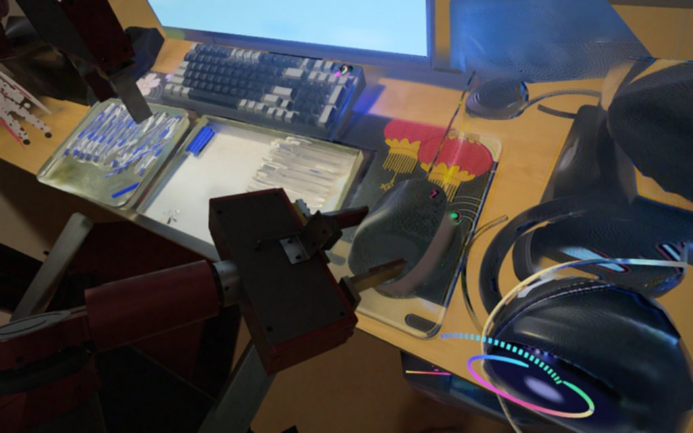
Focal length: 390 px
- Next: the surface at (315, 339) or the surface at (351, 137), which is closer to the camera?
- It's the surface at (315, 339).
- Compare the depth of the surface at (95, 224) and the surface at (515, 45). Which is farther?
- That would be the surface at (95, 224).
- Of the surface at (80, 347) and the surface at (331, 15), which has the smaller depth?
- The surface at (80, 347) is nearer.
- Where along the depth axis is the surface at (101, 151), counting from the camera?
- Maybe 70.1 centimetres.
